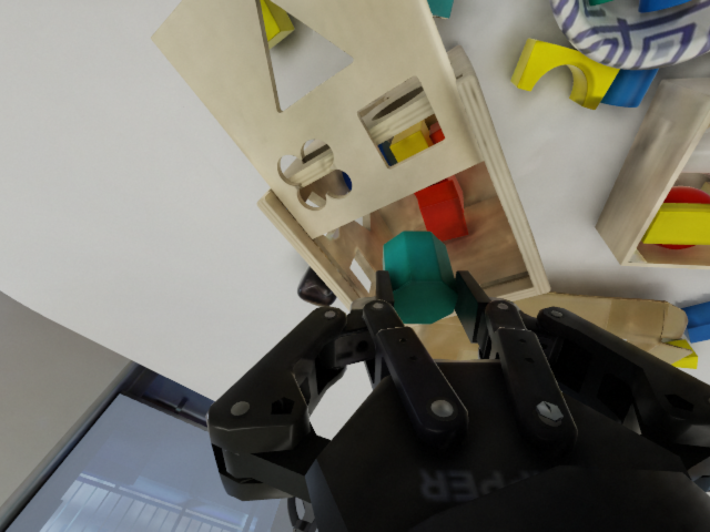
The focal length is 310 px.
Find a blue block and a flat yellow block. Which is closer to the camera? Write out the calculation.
Blue block: at (709, 314), depth ≈ 34.2 cm
Flat yellow block: at (665, 224), depth ≈ 24.1 cm
Comparison: 24.1 < 34.2
Closer to the camera: flat yellow block
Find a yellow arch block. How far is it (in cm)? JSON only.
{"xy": [550, 57], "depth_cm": 21.4}
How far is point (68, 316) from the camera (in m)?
0.599
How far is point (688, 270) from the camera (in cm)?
33.2
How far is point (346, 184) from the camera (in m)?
0.287
